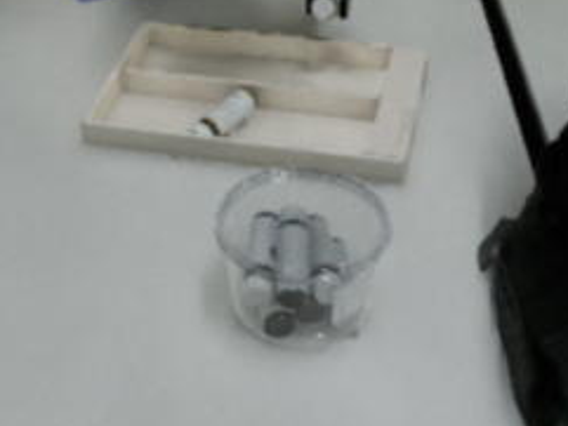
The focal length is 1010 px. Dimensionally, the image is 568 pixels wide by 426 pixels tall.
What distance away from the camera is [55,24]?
107.1 centimetres

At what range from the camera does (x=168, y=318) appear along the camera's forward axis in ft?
2.43

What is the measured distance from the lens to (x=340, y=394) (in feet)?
2.25

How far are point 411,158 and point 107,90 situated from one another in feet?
0.93

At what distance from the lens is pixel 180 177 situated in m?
0.87

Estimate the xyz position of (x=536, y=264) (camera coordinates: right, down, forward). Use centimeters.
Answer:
(17.5, 3.6, 70.0)

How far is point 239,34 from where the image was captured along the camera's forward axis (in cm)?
100.3

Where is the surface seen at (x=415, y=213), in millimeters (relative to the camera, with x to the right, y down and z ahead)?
(108, 1, 831)

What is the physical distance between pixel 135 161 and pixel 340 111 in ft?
0.63

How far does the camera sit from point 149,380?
69.6 centimetres

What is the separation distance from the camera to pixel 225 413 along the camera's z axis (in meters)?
0.67

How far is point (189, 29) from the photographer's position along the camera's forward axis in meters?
1.01

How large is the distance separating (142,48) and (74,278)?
0.32 m
